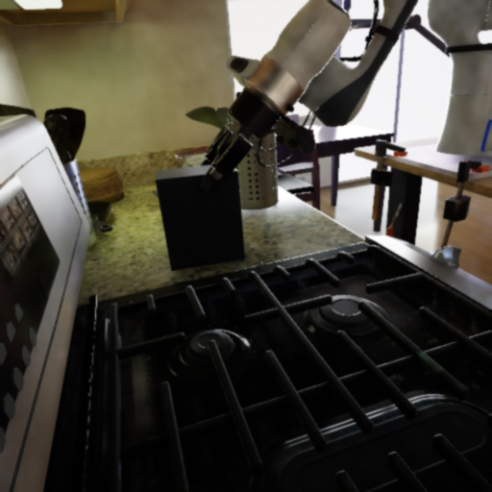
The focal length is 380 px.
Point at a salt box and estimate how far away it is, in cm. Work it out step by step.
Pixel: (215, 215)
Edges: (195, 166), (211, 264)
Apparent span = √((211 - 195)² + (264 - 166)²) = 99 px
Actual span ≈ 17.3 cm
Distance from the camera = focal length · actual span / apparent span = 380 · 17.3 / 99 = 66.4 cm
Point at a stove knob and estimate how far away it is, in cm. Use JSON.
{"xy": [449, 258], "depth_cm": 60.8}
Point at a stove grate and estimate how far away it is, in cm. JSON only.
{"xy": [454, 459], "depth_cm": 29.4}
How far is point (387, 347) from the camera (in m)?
0.483
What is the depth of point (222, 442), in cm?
37.7
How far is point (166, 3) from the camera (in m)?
1.127
